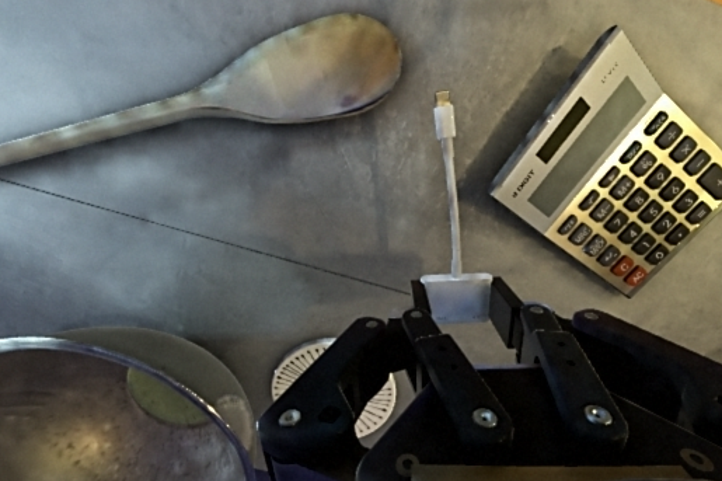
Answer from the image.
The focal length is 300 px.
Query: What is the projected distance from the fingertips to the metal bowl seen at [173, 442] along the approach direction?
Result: Approx. 4.4 cm
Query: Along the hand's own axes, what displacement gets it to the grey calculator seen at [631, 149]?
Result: 10.7 cm to the right, 7.6 cm up, 3.9 cm forward
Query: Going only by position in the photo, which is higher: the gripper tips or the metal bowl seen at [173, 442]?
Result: The gripper tips
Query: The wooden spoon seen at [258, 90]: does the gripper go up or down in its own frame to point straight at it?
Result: Up
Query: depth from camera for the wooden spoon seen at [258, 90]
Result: Approx. 17.5 cm
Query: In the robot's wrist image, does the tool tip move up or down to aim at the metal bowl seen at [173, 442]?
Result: Down
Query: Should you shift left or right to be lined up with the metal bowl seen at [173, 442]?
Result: Left
